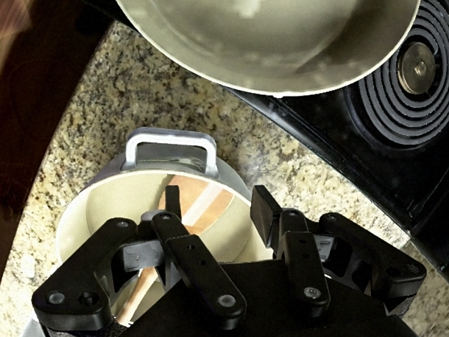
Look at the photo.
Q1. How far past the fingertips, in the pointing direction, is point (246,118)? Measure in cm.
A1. 18.2 cm

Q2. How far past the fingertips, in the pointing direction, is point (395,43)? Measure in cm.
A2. 3.9 cm

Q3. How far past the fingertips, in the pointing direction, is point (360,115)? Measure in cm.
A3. 12.9 cm

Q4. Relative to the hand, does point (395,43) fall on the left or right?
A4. right

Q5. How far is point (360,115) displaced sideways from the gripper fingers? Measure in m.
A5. 0.197 m to the right

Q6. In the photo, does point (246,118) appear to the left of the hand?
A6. no

